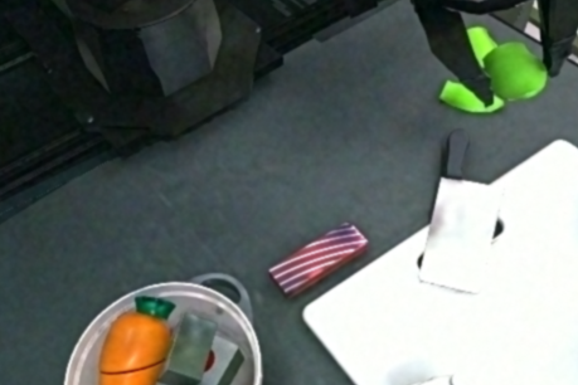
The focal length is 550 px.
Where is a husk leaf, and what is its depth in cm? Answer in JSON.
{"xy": [504, 59], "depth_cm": 33.8}
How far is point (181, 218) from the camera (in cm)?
46.3
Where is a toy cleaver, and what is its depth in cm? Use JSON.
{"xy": [453, 256], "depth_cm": 41.1}
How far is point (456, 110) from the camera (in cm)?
51.0
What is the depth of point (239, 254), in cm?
43.7
